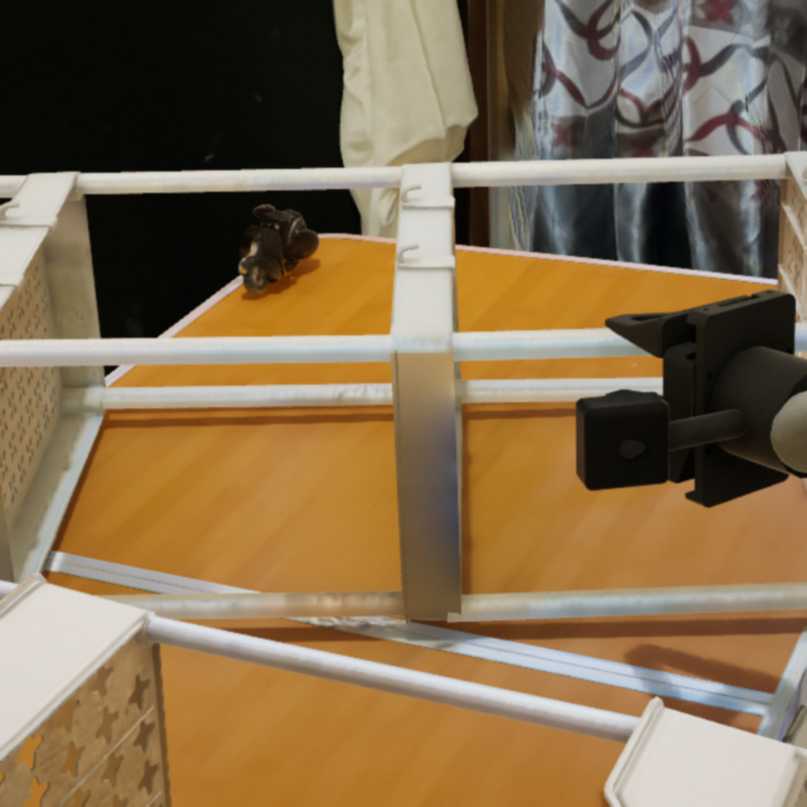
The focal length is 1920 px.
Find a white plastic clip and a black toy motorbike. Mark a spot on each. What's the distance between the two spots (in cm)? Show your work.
White plastic clip: at (412, 203), depth ≈ 125.4 cm
Black toy motorbike: at (257, 243), depth ≈ 164.1 cm
Gap across the image ≈ 13.1 cm
Depth gap = 164.1 − 125.4 = 38.7 cm
Total distance = √(gap across the image² + depth gap²) = √(13.1² + 38.7²) = 40.9 cm
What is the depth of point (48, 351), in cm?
107.6
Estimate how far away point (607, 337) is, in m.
1.06
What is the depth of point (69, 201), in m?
1.37
